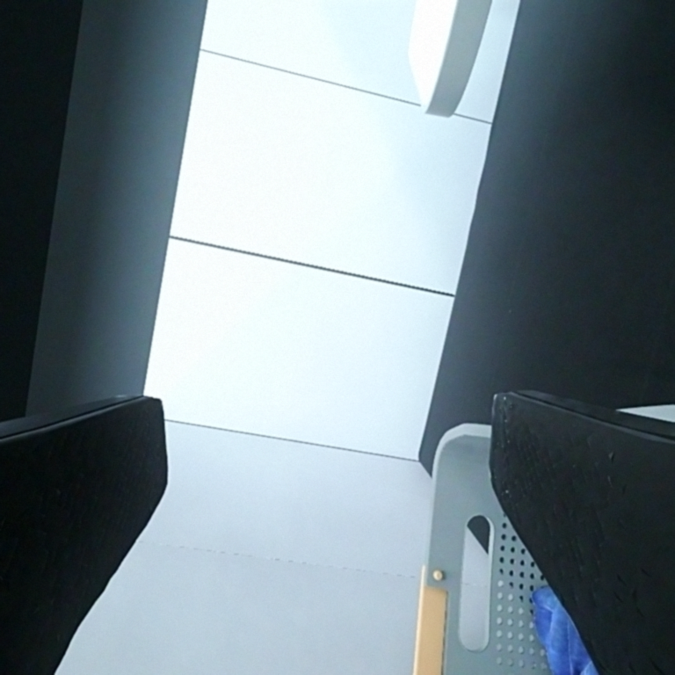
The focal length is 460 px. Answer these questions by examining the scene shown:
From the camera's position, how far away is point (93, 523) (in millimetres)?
73

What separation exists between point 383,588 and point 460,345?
0.525m

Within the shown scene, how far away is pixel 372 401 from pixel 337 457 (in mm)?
155

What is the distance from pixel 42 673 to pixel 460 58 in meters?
0.251

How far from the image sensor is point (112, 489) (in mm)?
78

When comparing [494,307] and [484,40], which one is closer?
[494,307]

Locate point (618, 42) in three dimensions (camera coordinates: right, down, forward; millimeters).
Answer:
(375, -394, 609)

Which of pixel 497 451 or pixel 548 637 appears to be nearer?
pixel 497 451

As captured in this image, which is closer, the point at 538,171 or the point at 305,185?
the point at 538,171

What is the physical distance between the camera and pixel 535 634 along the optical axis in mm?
415

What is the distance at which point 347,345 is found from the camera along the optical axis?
1.056 metres

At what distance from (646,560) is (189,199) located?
105.4cm

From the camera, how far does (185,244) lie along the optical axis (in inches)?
39.35

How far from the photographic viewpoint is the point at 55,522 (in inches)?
2.50

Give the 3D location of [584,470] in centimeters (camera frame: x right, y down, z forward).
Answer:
(3.6, 1.9, 6.6)

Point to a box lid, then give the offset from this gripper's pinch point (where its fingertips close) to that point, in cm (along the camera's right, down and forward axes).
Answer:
(455, 54), offset (5.7, -15.2, 11.3)

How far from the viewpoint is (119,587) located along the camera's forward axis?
1.585 feet

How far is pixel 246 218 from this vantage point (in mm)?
1005
